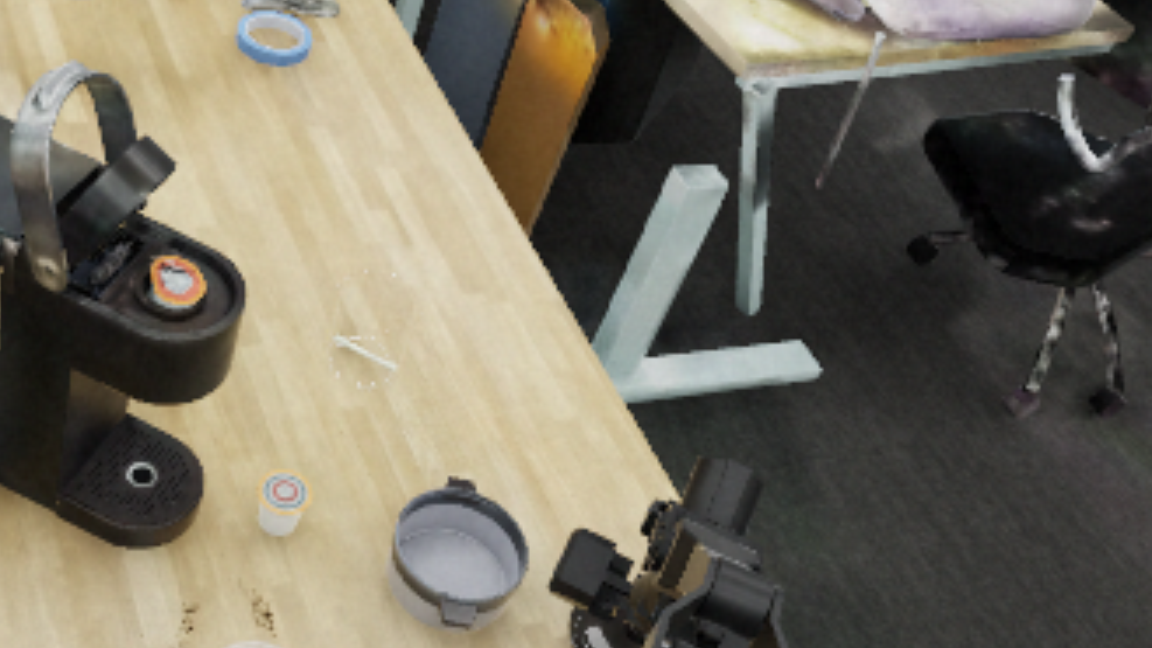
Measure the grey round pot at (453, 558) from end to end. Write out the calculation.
True size ≈ 13.0 cm
Edges: (403, 508), (504, 609)
Apparent size = √((504 − 403)² + (609 − 508)²) = 143 px
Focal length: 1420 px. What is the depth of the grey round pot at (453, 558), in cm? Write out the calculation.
Distance from the camera = focal length × true size ÷ apparent size = 1420 × 13.0 ÷ 143 = 129.1 cm
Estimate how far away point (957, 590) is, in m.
2.407
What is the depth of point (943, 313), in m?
2.969
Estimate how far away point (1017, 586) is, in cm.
244.3
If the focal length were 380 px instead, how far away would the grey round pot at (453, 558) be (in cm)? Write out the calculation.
Distance from the camera = focal length × true size ÷ apparent size = 380 × 13.0 ÷ 143 = 34.5 cm
